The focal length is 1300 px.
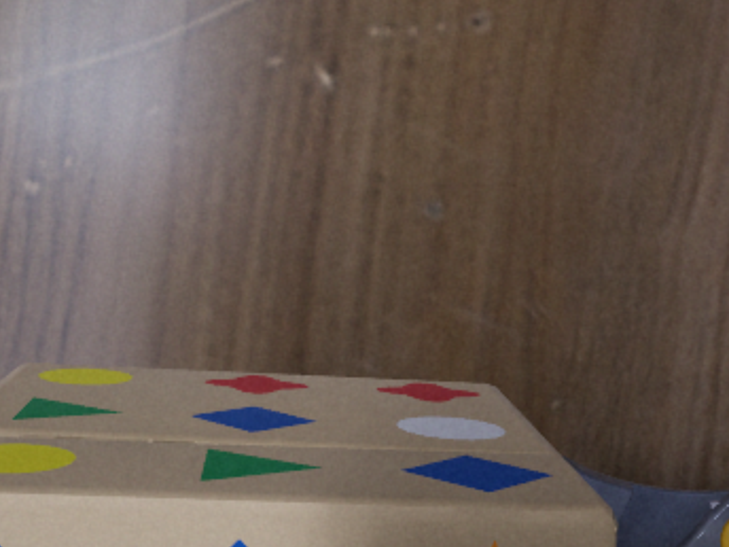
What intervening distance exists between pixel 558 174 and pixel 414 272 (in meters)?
0.041

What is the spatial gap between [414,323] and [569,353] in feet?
0.123

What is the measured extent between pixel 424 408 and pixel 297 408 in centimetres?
1.3

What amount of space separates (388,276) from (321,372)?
0.028 metres

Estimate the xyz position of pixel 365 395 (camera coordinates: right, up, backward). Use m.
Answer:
(0.000, -0.013, -0.136)

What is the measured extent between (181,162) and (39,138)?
0.034m

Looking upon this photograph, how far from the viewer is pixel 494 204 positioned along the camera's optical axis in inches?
12.22

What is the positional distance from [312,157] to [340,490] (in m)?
0.215

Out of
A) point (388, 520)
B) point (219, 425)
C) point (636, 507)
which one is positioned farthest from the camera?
point (636, 507)

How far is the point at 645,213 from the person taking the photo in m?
0.313

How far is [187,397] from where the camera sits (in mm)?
129

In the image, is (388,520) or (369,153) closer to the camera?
(388,520)

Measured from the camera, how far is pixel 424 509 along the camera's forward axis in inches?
3.71

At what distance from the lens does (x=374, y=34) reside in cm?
30.6

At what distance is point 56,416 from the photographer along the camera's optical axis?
11.6cm

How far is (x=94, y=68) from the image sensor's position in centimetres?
30.2

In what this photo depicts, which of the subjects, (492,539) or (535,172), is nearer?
(492,539)

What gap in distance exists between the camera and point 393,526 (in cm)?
9.4

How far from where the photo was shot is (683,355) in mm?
316

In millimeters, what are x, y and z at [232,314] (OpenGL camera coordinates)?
(-32, -10, -308)

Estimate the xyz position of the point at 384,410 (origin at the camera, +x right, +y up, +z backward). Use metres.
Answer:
(0.002, -0.013, -0.128)

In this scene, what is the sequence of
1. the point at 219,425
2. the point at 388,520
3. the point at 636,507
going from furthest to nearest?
the point at 636,507 → the point at 219,425 → the point at 388,520

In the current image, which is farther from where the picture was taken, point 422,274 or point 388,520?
point 422,274
